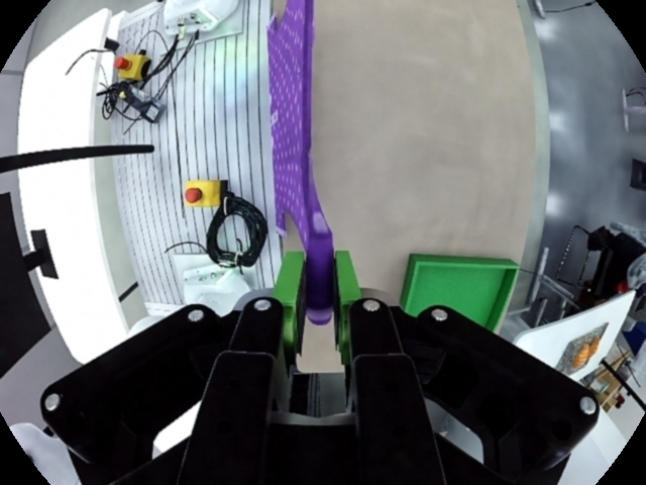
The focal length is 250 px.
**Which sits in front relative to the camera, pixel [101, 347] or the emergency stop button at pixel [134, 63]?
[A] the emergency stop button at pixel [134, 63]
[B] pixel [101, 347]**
A

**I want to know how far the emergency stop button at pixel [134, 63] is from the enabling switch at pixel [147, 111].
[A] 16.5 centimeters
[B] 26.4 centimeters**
A

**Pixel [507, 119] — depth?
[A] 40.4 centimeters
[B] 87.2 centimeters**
A

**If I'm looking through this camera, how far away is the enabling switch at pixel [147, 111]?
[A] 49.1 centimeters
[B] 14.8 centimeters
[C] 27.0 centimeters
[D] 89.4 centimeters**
A

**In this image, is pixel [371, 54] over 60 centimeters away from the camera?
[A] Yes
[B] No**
B

